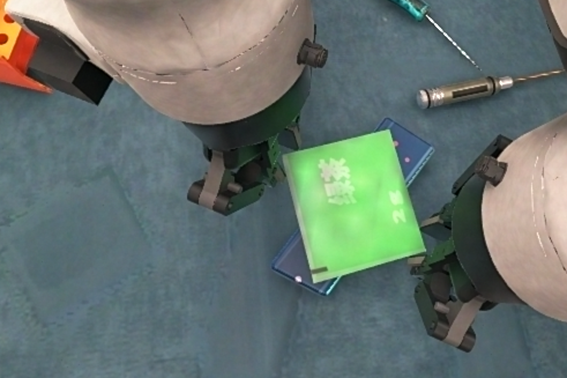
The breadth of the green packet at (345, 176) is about 8.5 cm.
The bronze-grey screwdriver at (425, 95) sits 50.3 cm from the camera.
